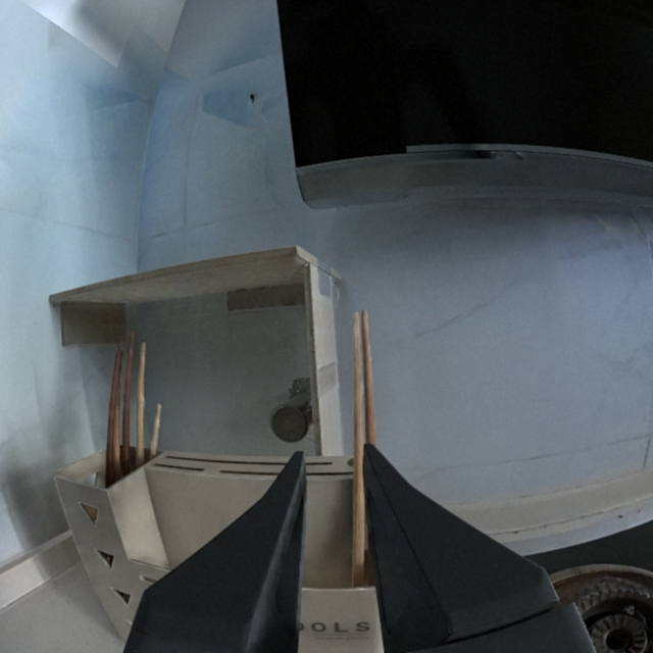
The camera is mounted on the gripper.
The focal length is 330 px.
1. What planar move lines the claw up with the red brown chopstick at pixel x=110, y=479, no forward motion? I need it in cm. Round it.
left 18 and down 11
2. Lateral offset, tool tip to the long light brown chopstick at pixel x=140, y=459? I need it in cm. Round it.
left 15
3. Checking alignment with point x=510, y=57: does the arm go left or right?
right
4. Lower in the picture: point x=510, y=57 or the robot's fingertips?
the robot's fingertips
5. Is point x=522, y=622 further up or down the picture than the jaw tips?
down
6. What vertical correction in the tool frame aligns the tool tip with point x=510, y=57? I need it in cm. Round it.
up 24
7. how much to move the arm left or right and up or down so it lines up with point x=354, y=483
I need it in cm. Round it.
right 1 and down 6
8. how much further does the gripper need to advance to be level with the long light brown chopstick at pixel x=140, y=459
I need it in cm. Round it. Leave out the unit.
8
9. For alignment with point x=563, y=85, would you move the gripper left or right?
right
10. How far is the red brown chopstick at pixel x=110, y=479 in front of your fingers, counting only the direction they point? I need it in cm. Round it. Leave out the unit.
6
